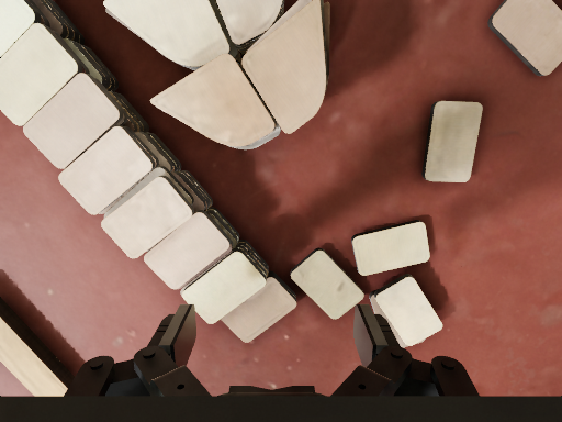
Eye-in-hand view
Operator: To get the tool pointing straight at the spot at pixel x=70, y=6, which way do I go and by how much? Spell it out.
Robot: Left by one hundred fifteen millimetres, up by one hundred sixty-four millimetres.
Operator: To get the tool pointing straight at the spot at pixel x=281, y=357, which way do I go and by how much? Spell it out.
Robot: Right by four millimetres, down by sixty-six millimetres.
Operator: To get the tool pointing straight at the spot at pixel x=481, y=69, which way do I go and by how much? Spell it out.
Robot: Right by one hundred twenty-one millimetres, up by one hundred thirty-one millimetres.
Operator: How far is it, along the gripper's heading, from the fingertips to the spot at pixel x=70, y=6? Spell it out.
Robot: Forty-eight millimetres.
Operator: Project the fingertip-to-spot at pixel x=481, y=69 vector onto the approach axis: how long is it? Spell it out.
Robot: Forty-nine millimetres.
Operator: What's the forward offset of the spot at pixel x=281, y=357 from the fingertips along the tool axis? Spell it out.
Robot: Forty-eight millimetres.
